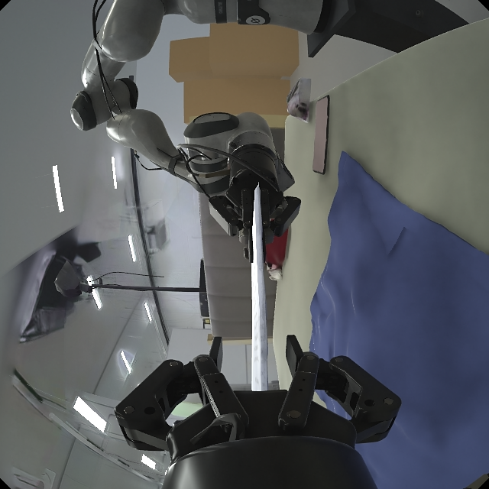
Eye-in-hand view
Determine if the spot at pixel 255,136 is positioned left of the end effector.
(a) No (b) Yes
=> (a) No
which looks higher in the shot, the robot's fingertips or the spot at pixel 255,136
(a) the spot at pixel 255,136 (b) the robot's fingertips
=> (a) the spot at pixel 255,136
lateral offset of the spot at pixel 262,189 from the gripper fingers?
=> 1.7 cm to the right
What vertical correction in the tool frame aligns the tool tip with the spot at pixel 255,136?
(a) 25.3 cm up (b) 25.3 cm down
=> (a) 25.3 cm up
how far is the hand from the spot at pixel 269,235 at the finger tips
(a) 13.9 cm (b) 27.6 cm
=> (a) 13.9 cm
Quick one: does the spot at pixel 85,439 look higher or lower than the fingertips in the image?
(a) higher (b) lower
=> (b) lower
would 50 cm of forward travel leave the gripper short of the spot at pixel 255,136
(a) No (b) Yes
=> (a) No
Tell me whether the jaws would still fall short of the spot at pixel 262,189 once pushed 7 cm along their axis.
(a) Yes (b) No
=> (a) Yes
